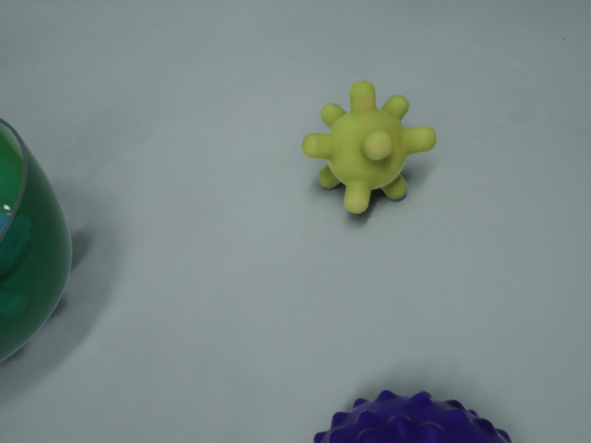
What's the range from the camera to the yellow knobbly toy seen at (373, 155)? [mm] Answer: 185
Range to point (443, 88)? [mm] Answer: 290
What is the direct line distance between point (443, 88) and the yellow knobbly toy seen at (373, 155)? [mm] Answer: 149
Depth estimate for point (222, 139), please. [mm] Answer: 284
